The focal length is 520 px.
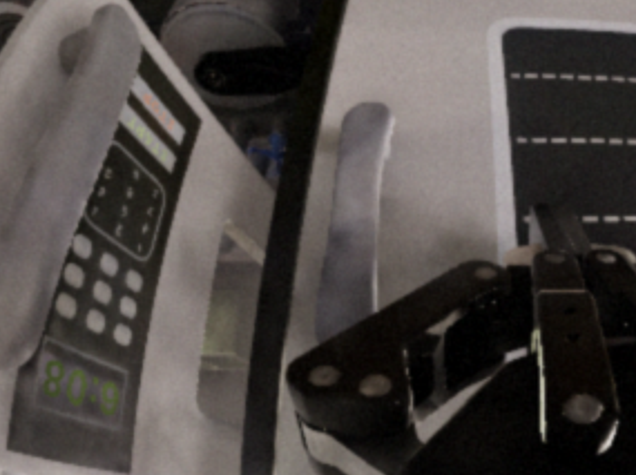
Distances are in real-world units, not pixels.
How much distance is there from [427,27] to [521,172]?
0.321ft

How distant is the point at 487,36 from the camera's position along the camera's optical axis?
0.23 meters

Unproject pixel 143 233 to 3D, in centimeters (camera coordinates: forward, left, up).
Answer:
(17.1, 6.0, 0.1)

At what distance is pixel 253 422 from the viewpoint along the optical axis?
17.0 cm

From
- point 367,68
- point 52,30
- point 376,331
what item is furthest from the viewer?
point 367,68

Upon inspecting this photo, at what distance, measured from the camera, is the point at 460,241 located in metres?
0.18

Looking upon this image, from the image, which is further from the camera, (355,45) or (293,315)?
(355,45)

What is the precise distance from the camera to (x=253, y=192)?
9.55 inches

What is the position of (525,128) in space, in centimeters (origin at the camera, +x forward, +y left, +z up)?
(19.8, -8.4, 4.6)

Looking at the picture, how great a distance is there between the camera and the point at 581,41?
214mm

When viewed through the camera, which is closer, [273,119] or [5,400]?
[5,400]

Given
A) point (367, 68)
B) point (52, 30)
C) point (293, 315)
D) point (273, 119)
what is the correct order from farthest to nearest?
point (273, 119) > point (367, 68) > point (293, 315) > point (52, 30)

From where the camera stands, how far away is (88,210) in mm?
147

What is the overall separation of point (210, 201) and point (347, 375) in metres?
0.14

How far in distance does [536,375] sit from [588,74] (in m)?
0.18

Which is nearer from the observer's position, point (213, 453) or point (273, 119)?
point (213, 453)

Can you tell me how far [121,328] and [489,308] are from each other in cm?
11.1

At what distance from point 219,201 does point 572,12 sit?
0.20m

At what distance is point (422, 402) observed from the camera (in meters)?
0.11

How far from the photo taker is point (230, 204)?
0.22 m

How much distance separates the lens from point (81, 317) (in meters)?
0.14

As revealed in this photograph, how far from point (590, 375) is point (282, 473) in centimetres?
11.9

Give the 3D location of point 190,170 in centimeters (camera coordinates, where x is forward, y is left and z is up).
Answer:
(19.8, 5.0, 2.5)
